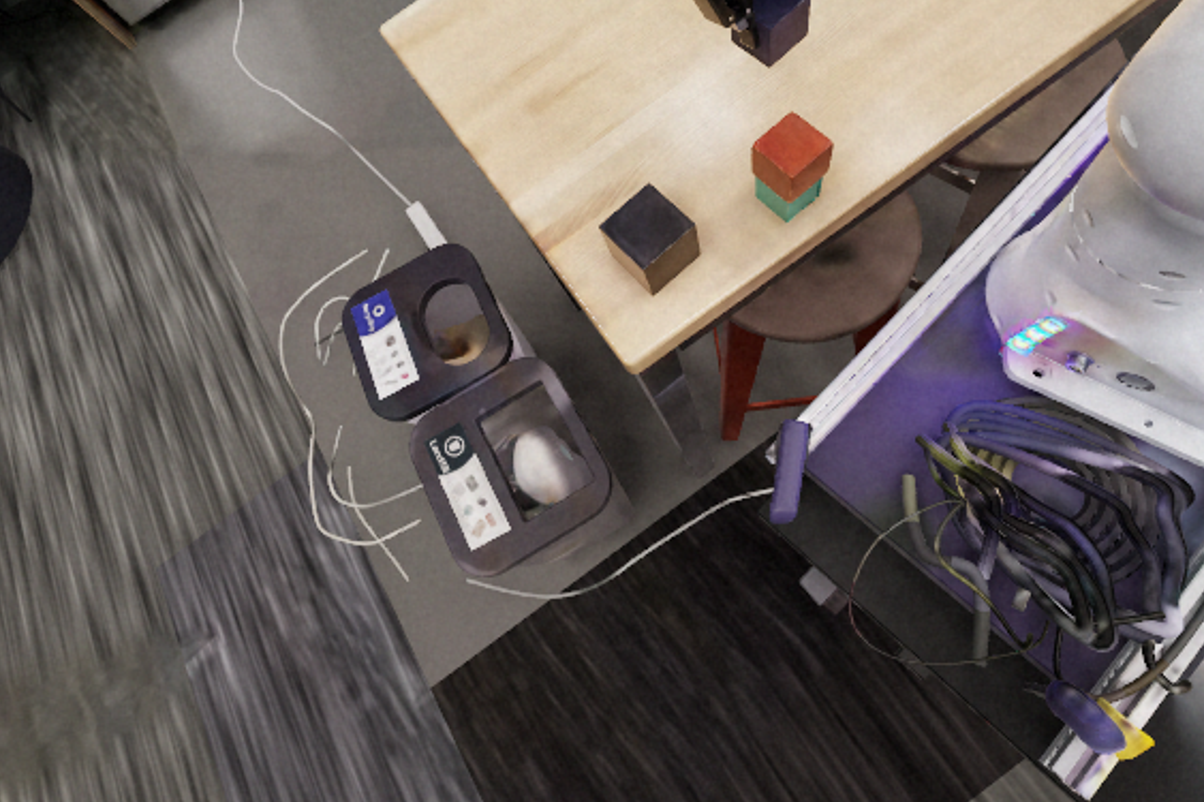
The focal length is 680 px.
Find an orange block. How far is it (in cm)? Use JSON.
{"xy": [785, 146], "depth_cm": 60.7}
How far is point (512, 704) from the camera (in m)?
1.487
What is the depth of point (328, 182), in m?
2.166
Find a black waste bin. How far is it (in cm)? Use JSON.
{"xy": [413, 324], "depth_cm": 128.9}
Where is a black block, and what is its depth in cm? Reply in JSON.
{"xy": [668, 234], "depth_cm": 63.2}
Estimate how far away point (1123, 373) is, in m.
0.511
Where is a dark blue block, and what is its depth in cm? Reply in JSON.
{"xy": [785, 9], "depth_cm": 58.7}
